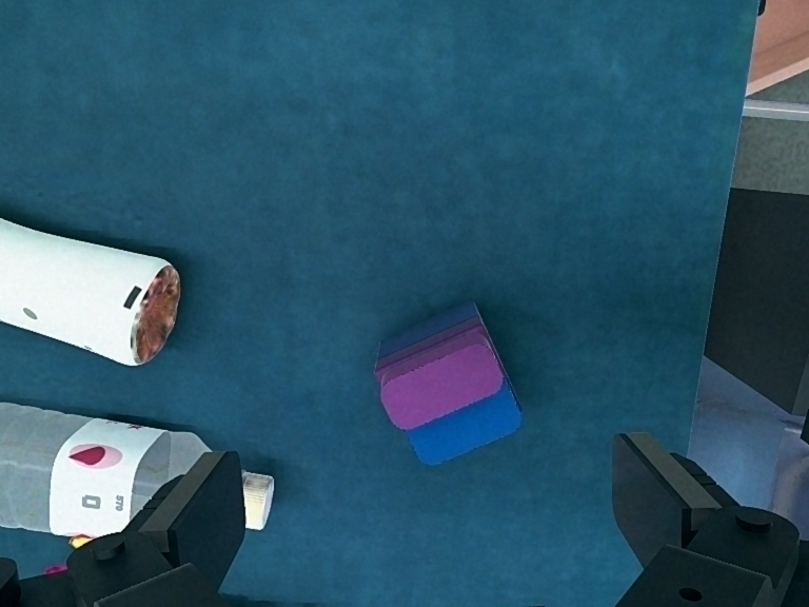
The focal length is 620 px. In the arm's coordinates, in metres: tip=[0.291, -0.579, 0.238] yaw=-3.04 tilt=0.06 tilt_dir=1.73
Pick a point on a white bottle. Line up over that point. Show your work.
White bottle: pixel (60, 299)
Spot straight below the gripper: (417, 278)
Offset right in the picture ≈ -0.189 m
Offset up in the picture ≈ 0.010 m, ignoring height (the point only appears below the landing spot because of the viewpoint)
Picture right, in the arm's axes = (cos(yaw), sin(yaw)) = (cos(-3.04), sin(-3.04)) = (-0.995, -0.101)
Picture up, in the arm's axes = (-sin(yaw), cos(yaw)) = (0.101, -0.995)
Move = offset right × picture right + offset up × picture up = -0.189 × (-0.995, -0.101) + 0.010 × (0.101, -0.995) = (0.189, 0.009) m
New position = tip + move = (0.291, -0.579) + (0.189, 0.009) = (0.480, -0.570) m
Length of the move = √(0.189² + 0.009²) = 0.189 m
Lined up before the move (within 0.02 m)? 0.189 ≥ 0.02, so no
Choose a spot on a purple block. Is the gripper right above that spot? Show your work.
Purple block: pixel (426, 397)
Spot straight below the gripper: (417, 278)
Offset right in the picture ≈ 0.001 m
Offset up in the picture ≈ -0.047 m
Picture right, in the arm's axes = (cos(yaw), sin(yaw)) = (cos(-3.04), sin(-3.04)) = (-0.995, -0.101)
Picture up, in the arm's axes = (-sin(yaw), cos(yaw)) = (0.101, -0.995)
Move = offset right × picture right + offset up × picture up = 0.001 × (-0.995, -0.101) + (-0.047) × (0.101, -0.995) = (-0.006, 0.047) m
New position = tip + move = (0.291, -0.579) + (-0.006, 0.047) = (0.285, -0.532) m
Length of the move = √((-0.006)² + 0.047²) = 0.047 m
Lined up (within 0.02 m)? 0.047 ≥ 0.02, so no
